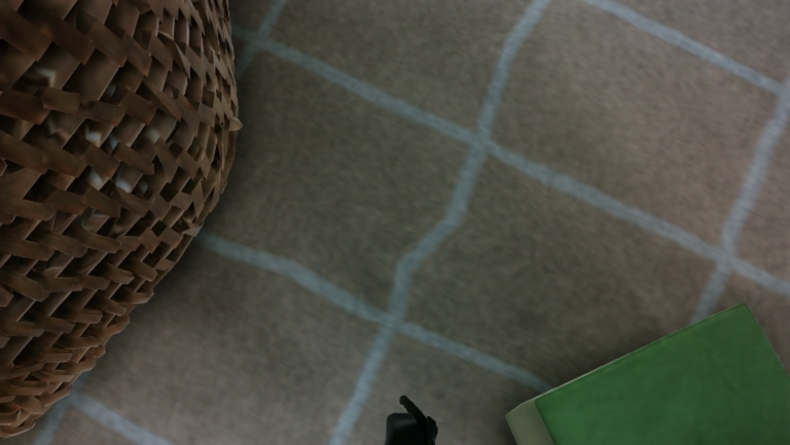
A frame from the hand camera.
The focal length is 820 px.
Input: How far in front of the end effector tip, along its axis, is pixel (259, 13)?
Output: 7.4 cm.
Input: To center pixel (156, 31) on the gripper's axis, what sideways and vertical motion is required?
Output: 7.5 cm to the left / 6.0 cm up.
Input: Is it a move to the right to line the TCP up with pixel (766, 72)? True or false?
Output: True.
